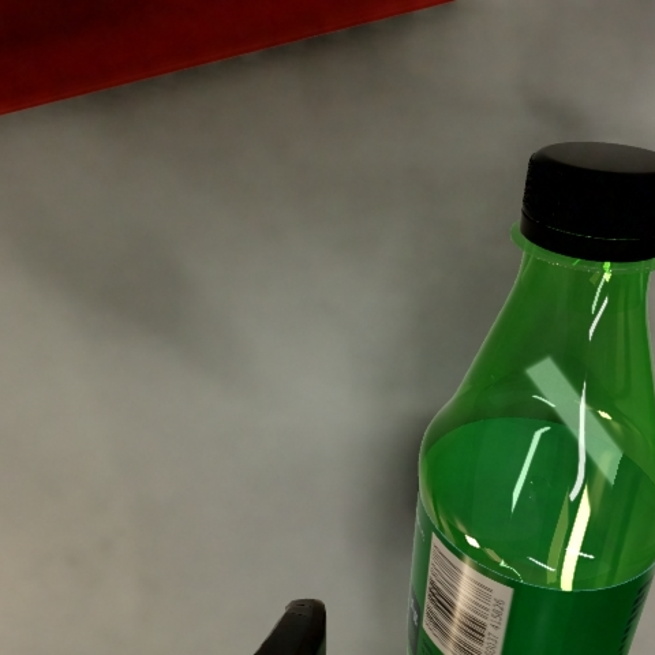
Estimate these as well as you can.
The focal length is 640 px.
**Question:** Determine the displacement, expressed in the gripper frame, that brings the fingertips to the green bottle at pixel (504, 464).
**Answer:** left 1.4 centimeters, up 2.3 centimeters, forward 2.9 centimeters

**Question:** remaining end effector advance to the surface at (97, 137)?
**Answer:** roughly 5.9 centimeters

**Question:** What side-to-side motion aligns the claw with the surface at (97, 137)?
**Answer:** left 10.9 centimeters

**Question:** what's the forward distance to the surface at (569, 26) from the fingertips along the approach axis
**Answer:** roughly 4.8 centimeters

